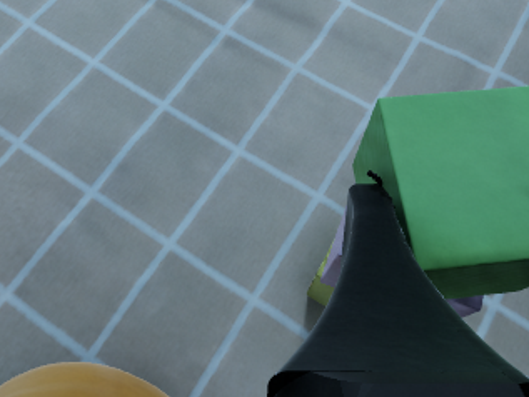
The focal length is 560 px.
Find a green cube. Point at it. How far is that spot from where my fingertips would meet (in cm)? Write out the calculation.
Where the fingertips would meet: at (455, 220), depth ~ 12.1 cm
Green cube: at (449, 152), depth ~ 10.7 cm
Forward = object depth - fingertip depth = 10.7 - 12.1 = -1.4 cm
Right of the fingertips ~ -0.6 cm
Down from the fingertips ~ -1.5 cm
Straight-line distance = sqrt(forward**2 + right**2 + down**2) = sqrt((-1.4)**2 + (-0.6)**2 + (-1.5)**2) = 2.1 cm
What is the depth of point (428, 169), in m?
0.105
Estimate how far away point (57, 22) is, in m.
0.263
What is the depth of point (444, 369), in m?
0.052
